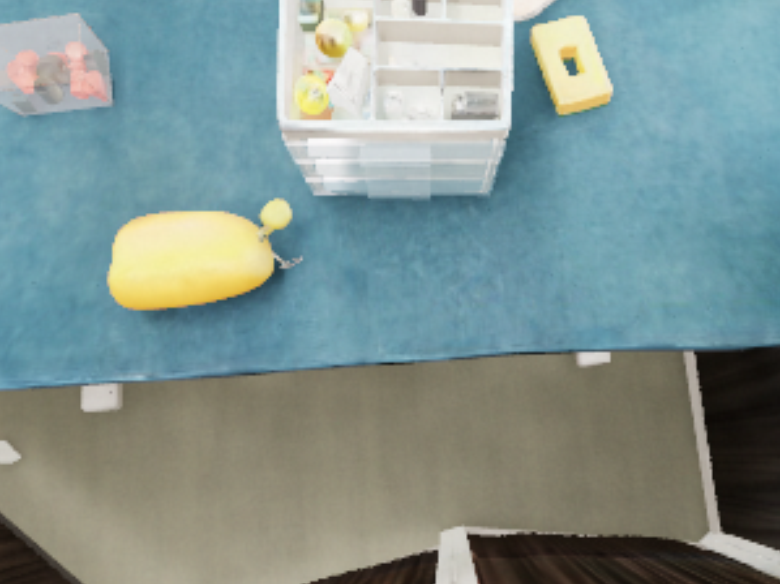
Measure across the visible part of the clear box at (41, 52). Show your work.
True size ≈ 10.2 cm
Edges: (38, 18), (48, 111)
Size in the image = √((48 − 38)² + (111 − 18)²) = 94 px
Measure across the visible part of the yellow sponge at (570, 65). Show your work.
True size ≈ 12.0 cm
Edges: (554, 20), (588, 111)
Size in the image = √((588 − 554)² + (111 − 20)²) = 97 px
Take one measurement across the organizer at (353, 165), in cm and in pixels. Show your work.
True size ≈ 21.1 cm
Edges: (279, 73), (510, 77)
Size in the image = √((510 − 279)² + (77 − 73)²) = 231 px
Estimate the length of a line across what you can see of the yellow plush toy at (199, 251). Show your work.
True size ≈ 9.8 cm
Edges: (195, 211), (206, 302)
Size in the image = √((206 − 195)² + (302 − 211)²) = 92 px
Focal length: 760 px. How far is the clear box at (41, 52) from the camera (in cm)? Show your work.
Depth = focal length × true size / size in the image = 760 × 10.2 / 94 = 82.5 cm
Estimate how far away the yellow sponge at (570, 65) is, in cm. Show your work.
Depth = focal length × true size / size in the image = 760 × 12.0 / 97 = 94.0 cm
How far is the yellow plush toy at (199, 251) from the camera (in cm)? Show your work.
Depth = focal length × true size / size in the image = 760 × 9.8 / 92 = 81.0 cm
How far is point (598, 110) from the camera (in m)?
0.940
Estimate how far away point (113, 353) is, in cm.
83.7
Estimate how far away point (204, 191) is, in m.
0.886
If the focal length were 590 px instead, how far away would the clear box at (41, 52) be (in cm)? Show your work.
Depth = focal length × true size / size in the image = 590 × 10.2 / 94 = 64.0 cm
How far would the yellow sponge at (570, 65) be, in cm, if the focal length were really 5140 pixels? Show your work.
Depth = focal length × true size / size in the image = 5140 × 12.0 / 97 = 635.9 cm
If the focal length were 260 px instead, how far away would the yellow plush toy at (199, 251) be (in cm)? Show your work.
Depth = focal length × true size / size in the image = 260 × 9.8 / 92 = 27.7 cm
